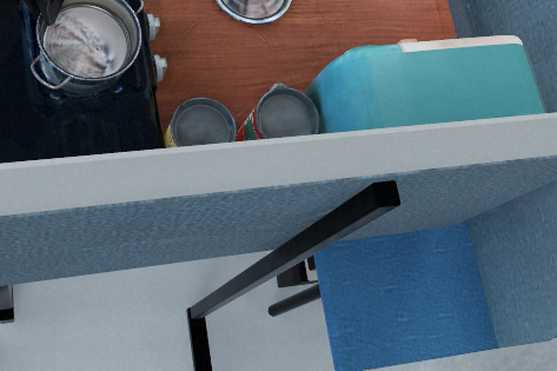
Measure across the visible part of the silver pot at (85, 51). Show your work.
Physical span ~ 9.9 cm
Opposite edges: (36, 38), (142, 34)
Apparent span = sqrt((142 - 36)**2 + (38 - 34)**2) = 106 px
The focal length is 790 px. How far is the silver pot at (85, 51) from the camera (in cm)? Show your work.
Distance = focal length * physical span / apparent span = 790 * 9.9 / 106 = 73.8 cm
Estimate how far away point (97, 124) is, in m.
0.765
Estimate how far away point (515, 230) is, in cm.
99.7
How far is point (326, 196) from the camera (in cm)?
68.1
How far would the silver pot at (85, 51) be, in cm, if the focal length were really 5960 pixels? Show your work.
Distance = focal length * physical span / apparent span = 5960 * 9.9 / 106 = 556.6 cm
